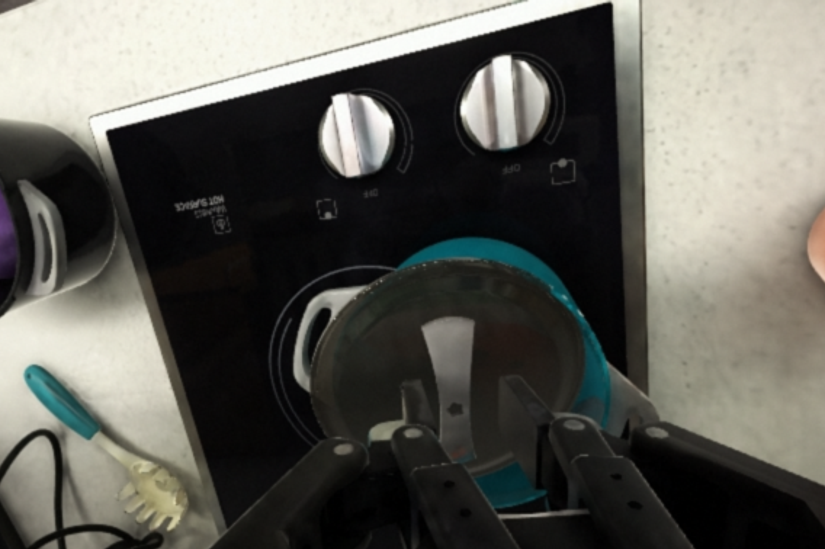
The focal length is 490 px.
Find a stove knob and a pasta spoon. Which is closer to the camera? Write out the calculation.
Stove knob: pixel (517, 112), depth ≈ 22.9 cm
Pasta spoon: pixel (160, 493), depth ≈ 38.3 cm
Depths: 22.9 < 38.3
Answer: stove knob
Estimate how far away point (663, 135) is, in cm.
22.9
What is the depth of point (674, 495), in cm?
12.1
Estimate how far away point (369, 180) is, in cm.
26.5
